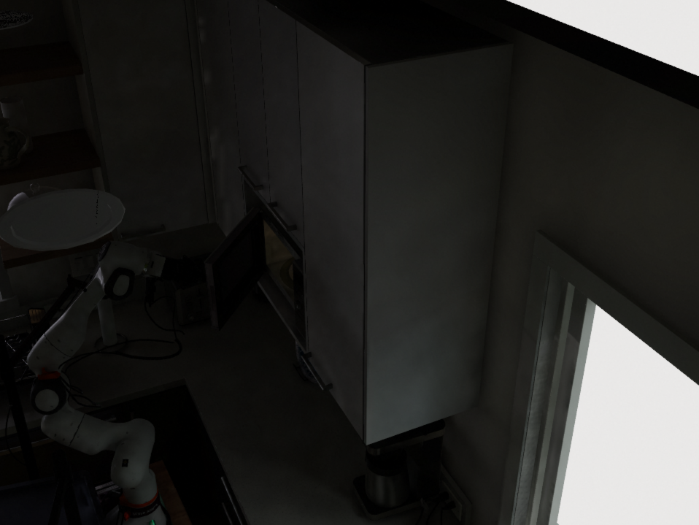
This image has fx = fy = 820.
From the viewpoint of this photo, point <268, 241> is 9.7ft away.
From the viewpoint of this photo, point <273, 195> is 8.5ft away.
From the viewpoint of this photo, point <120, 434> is 8.5ft away.
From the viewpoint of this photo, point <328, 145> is 6.7ft away.
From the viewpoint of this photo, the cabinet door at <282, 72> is 7.3ft away.
